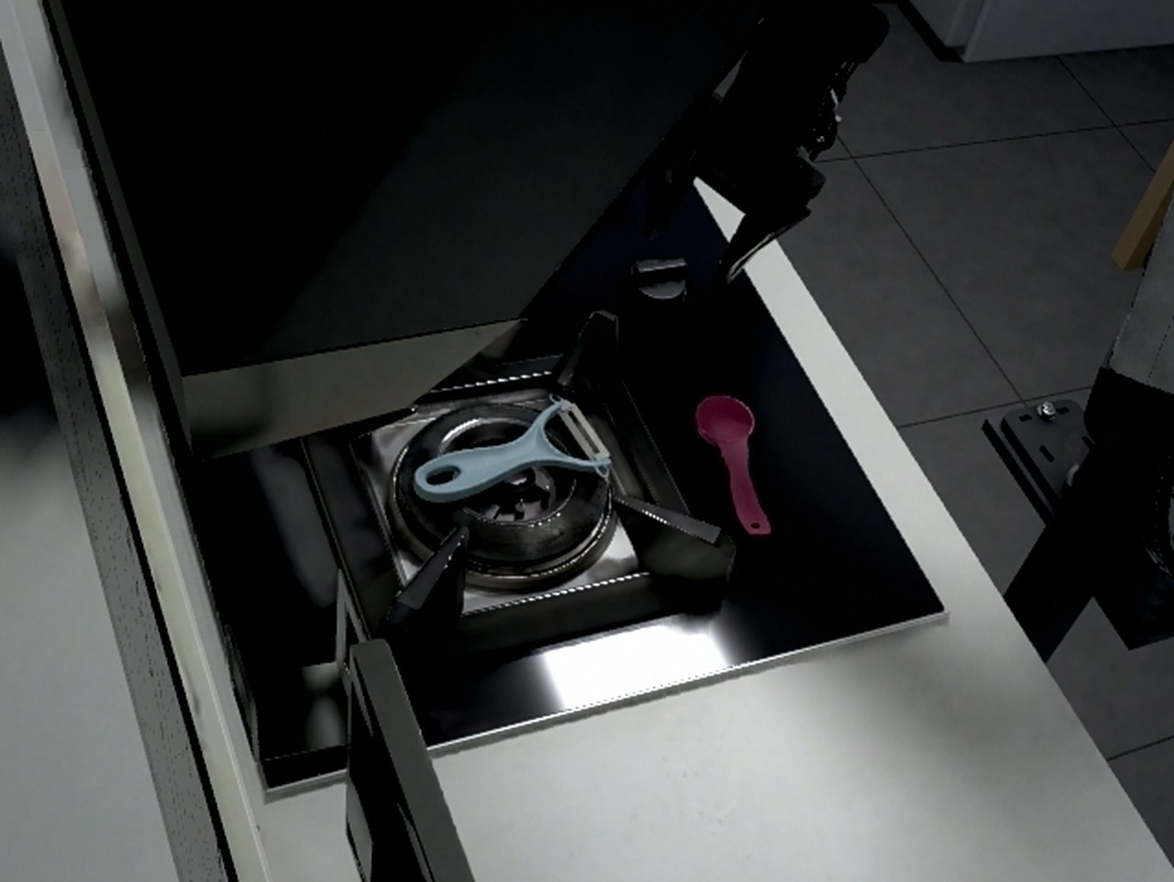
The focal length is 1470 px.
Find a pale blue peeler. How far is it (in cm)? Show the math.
Pixel: (471, 477)
Opposite edges: (437, 457), (595, 432)
Apparent span = sqrt((595 - 437)^2 + (457 - 432)^2) = 160 px
True span ≈ 10.4 cm
Distance from the camera = focal length * true span / apparent span = 1470 * 10.4 / 160 = 95.5 cm
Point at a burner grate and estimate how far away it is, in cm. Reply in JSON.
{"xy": [702, 569], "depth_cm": 91.8}
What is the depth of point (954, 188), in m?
2.636
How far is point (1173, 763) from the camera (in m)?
1.971
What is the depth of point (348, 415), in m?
0.526
